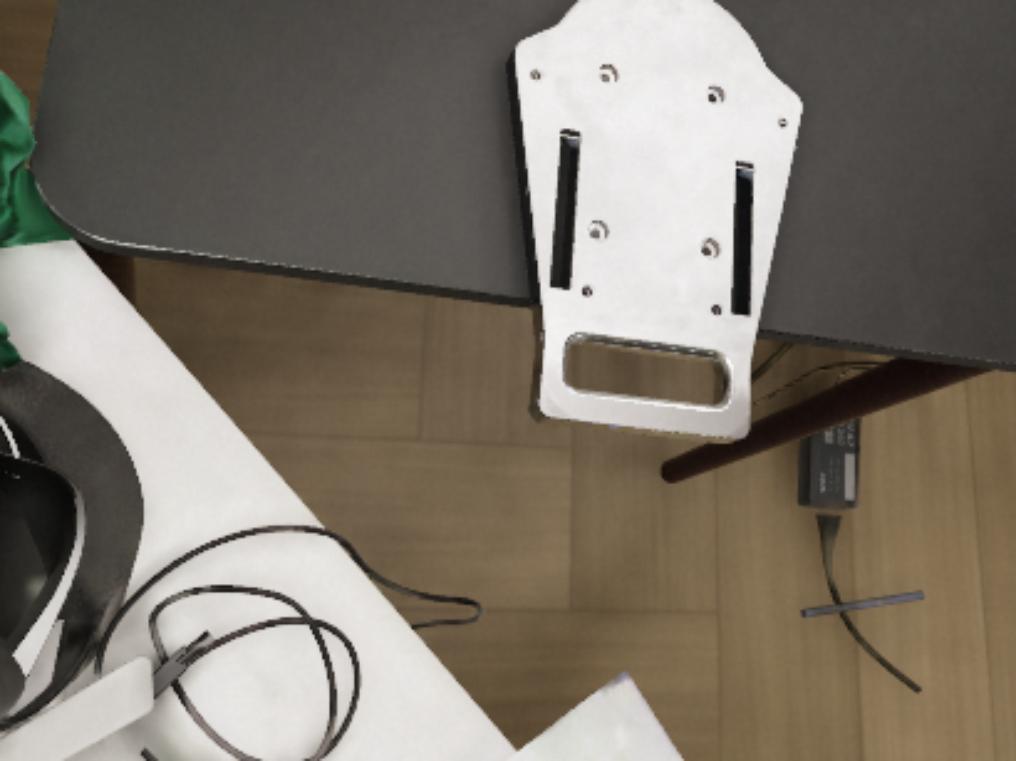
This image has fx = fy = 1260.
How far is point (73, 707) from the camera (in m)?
0.60
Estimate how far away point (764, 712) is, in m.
1.48
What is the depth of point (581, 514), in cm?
148.1
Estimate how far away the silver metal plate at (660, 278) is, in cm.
77.5
